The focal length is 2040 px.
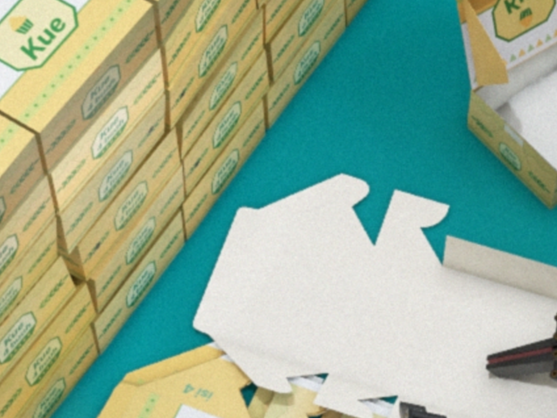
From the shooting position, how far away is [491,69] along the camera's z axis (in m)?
1.921

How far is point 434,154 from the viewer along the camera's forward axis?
79.26 inches

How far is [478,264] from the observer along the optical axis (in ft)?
6.311

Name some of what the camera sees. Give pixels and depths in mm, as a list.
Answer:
- open yellow snack box (530, 3): 1960 mm

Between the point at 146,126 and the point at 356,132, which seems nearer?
the point at 146,126

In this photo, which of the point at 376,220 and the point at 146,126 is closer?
the point at 146,126

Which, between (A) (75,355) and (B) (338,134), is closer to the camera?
(A) (75,355)

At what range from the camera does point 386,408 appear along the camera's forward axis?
6.135ft

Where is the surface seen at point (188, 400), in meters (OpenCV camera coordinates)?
(-0.083, 0.176, 1.876)

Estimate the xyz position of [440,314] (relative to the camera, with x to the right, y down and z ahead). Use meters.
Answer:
(0.153, 0.100, 1.927)

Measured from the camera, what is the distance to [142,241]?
6.122 ft

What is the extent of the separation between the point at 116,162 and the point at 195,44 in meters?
0.124

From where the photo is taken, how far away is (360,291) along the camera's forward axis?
1939 millimetres

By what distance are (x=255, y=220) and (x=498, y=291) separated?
0.242 metres

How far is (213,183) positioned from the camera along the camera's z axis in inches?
77.07

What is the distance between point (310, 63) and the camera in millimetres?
2042

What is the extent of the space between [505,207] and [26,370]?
0.504 metres

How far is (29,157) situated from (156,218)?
1.018 ft
